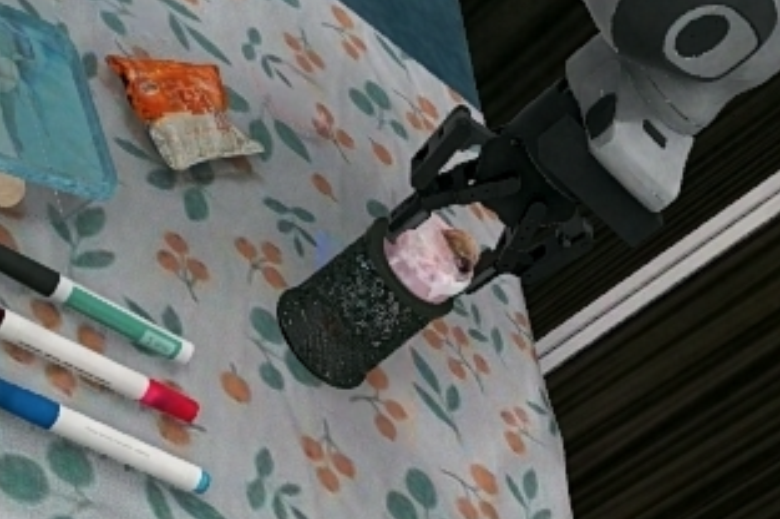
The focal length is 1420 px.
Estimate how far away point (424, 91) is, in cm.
144.9
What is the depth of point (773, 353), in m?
1.493
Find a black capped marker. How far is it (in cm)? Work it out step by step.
Pixel: (110, 310)
Edges: (57, 287), (191, 356)
Size in pixels = √((191 − 57)² + (356 − 287)²) = 151 px
Real size ≈ 9.8 cm
Distance = focal length × real size ÷ size in pixels = 1420 × 9.8 ÷ 151 = 92.2 cm
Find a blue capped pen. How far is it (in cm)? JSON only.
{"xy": [168, 472], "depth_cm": 83.4}
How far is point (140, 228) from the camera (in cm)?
96.1
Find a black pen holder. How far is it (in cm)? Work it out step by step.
Pixel: (372, 245)
Edges: (325, 264), (394, 351)
Size in pixels = √((394 − 325)² + (351 − 264)²) = 111 px
Real size ≈ 7.9 cm
Distance = focal length × real size ÷ size in pixels = 1420 × 7.9 ÷ 111 = 101.1 cm
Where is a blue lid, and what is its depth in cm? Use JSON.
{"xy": [23, 126], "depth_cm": 84.8}
